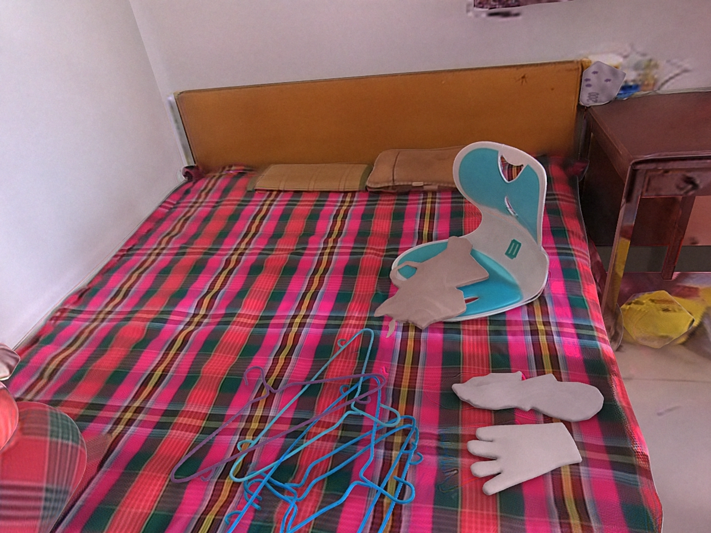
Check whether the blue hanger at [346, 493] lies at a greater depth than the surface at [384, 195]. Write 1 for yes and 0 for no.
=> 0
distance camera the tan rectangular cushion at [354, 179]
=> Roughly 1.78 m.
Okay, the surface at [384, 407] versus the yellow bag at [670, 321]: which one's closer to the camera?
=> The surface at [384, 407].
